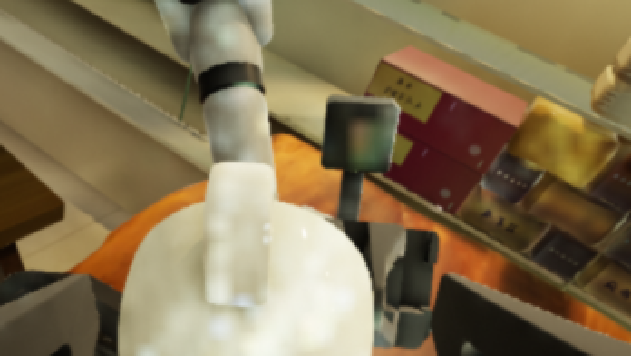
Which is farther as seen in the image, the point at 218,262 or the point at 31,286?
the point at 31,286

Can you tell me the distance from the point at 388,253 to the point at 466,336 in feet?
0.454

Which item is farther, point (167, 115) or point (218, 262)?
point (167, 115)

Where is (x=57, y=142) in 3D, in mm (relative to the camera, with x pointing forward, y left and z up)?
(1649, 959, 129)

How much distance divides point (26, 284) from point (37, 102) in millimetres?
1402

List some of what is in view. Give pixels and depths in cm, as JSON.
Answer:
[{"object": "white cup", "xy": [236, 327], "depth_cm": 13.1}]

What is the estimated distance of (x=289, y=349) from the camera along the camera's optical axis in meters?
0.133

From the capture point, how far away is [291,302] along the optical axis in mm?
140

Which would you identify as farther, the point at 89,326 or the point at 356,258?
the point at 356,258

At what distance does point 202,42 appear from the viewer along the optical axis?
0.440 meters

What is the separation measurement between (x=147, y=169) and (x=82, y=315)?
1.497 meters

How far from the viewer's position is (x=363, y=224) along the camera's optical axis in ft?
0.867

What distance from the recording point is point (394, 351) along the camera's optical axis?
60.5 cm

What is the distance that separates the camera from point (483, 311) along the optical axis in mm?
80

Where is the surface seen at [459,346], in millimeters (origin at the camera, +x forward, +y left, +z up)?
(88, -26, -32)

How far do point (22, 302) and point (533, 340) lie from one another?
0.077 meters

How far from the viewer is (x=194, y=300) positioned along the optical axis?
13.6 cm

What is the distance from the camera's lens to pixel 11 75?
1629mm
